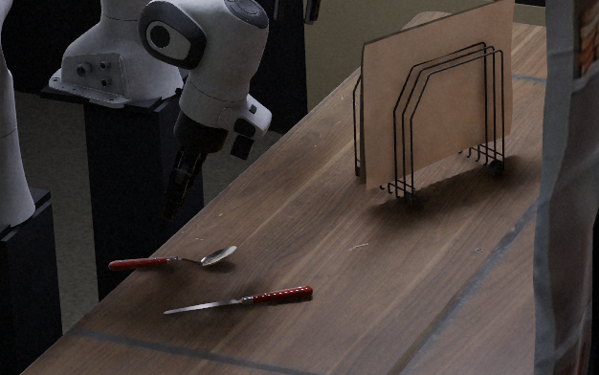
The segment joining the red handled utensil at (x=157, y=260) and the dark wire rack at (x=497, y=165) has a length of 0.58 meters.
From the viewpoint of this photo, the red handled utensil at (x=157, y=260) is 4.16 meters away.
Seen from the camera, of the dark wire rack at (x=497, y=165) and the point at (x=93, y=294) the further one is the point at (x=93, y=294).
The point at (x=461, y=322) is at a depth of 3.98 meters.
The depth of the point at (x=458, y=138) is 4.39 meters.
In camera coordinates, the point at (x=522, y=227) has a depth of 4.24 meters.
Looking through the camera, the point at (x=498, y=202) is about 4.32 meters away.
